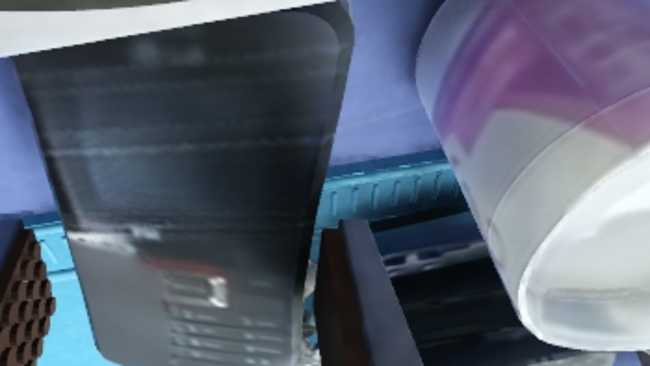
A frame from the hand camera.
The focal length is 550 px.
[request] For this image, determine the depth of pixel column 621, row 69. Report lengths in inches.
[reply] 4.0 inches
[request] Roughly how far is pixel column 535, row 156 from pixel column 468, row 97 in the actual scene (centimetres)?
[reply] 2.3 centimetres
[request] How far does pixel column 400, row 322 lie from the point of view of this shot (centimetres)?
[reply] 8.1 centimetres
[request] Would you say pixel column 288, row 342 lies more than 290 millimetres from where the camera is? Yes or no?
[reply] No
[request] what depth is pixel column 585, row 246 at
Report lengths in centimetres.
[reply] 12.7 centimetres
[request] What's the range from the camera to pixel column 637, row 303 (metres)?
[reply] 0.147 metres
